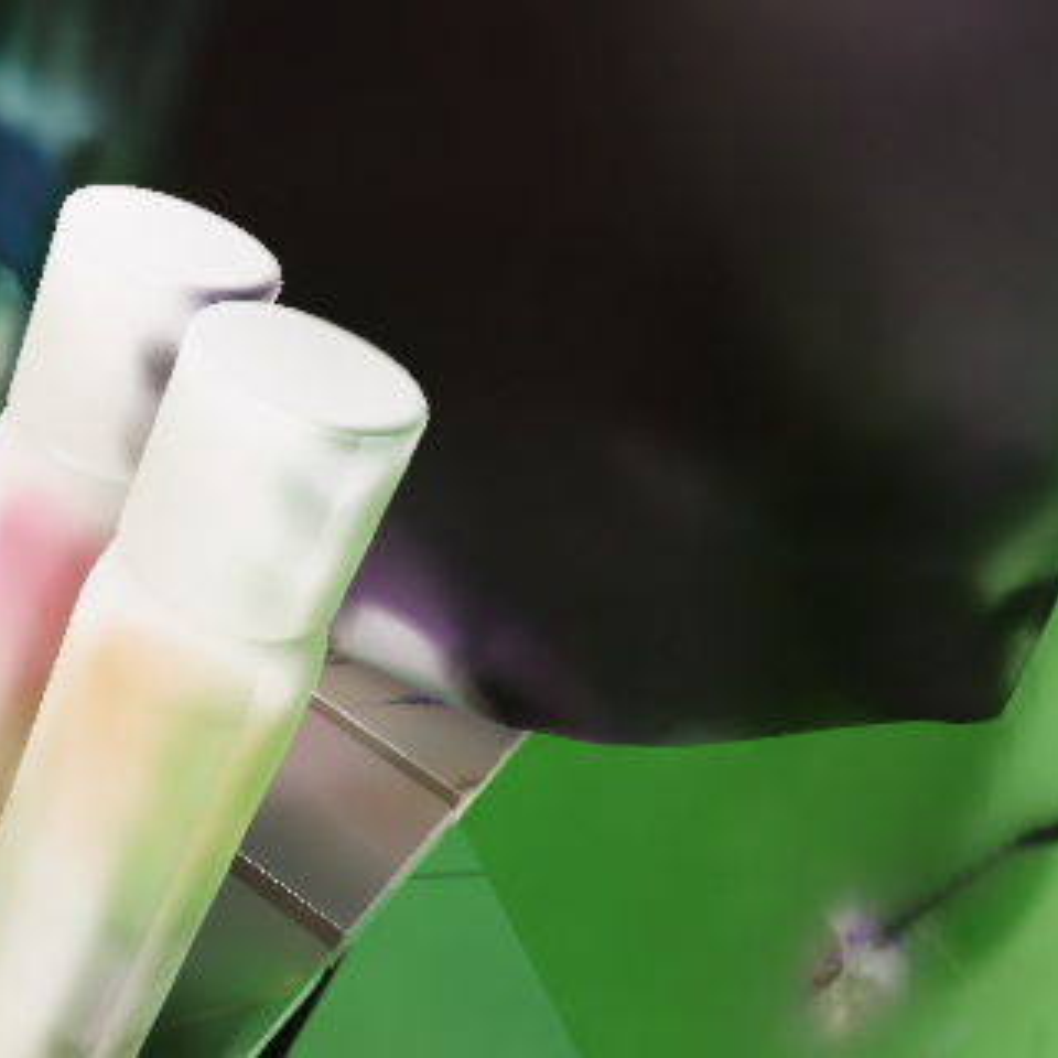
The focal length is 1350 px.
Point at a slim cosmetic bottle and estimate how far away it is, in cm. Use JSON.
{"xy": [120, 867], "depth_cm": 16.7}
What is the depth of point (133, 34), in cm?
32.4
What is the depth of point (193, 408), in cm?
14.1
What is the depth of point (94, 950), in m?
0.175
